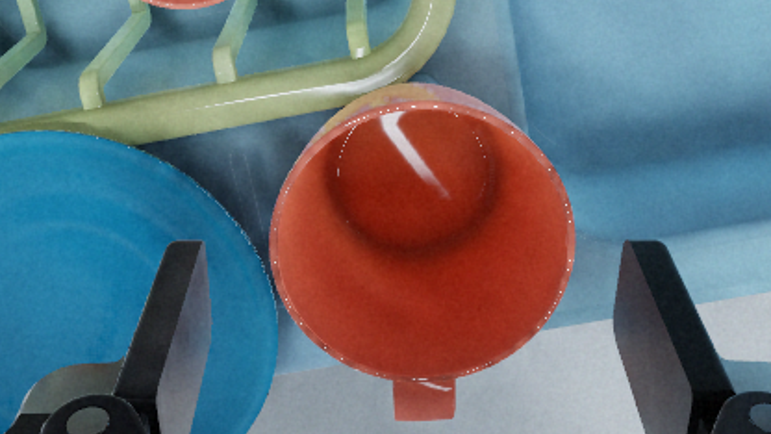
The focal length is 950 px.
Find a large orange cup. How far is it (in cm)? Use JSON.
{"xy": [436, 208], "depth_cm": 22.0}
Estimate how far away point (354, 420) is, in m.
0.357
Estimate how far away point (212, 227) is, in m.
0.216
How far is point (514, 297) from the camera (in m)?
0.196
